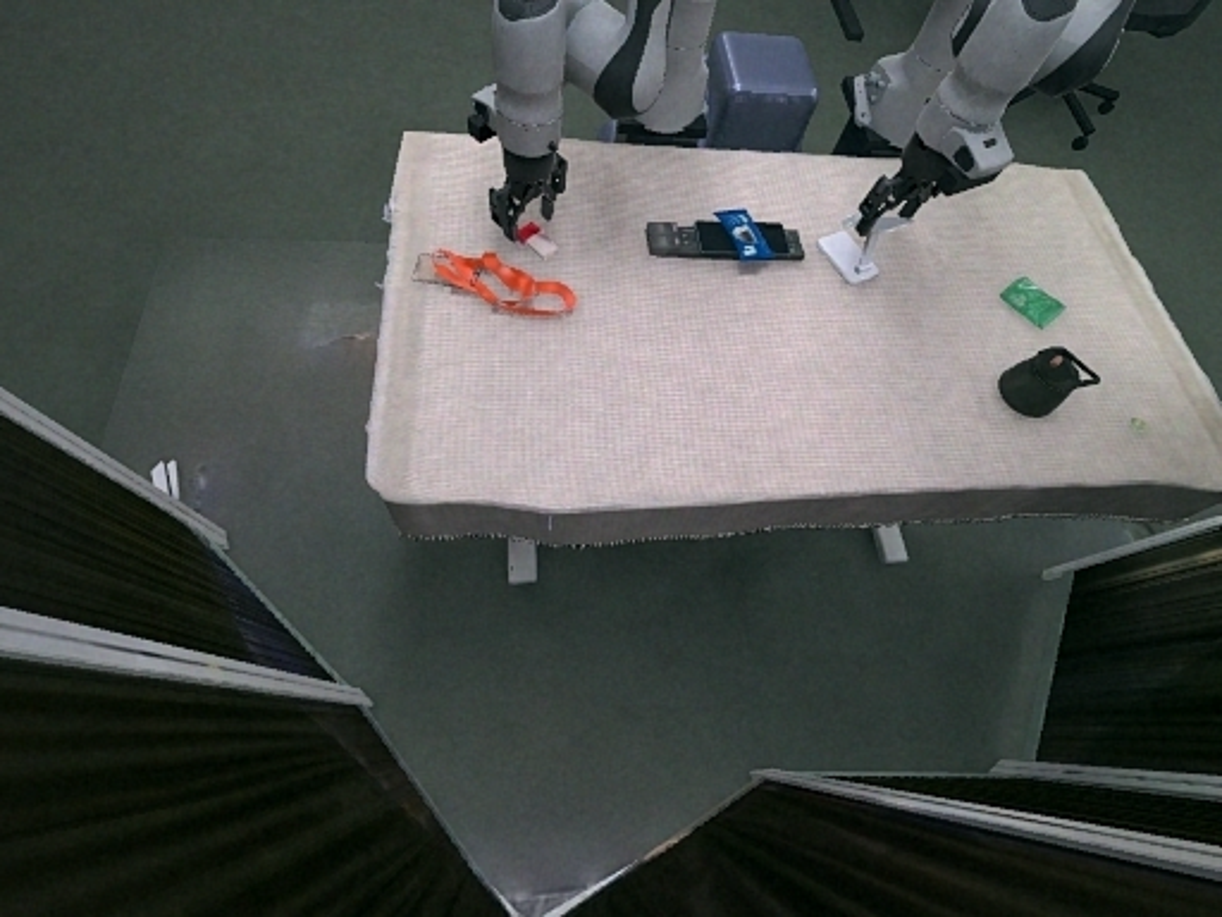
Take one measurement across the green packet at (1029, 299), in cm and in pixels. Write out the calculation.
True size ≈ 9.6 cm
Edges: (1010, 284), (1054, 319)
Size in pixels = √((1054 − 1010)² + (319 − 284)²) = 56 px
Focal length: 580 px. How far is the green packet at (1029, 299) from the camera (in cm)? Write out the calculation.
Depth = focal length × true size ÷ size in pixels = 580 × 9.6 ÷ 56 = 99.4 cm
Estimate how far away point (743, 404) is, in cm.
86.9
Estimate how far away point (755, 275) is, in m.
0.983
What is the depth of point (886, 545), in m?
1.571
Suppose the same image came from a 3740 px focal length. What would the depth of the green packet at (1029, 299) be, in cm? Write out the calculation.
Depth = focal length × true size ÷ size in pixels = 3740 × 9.6 ÷ 56 = 641.1 cm
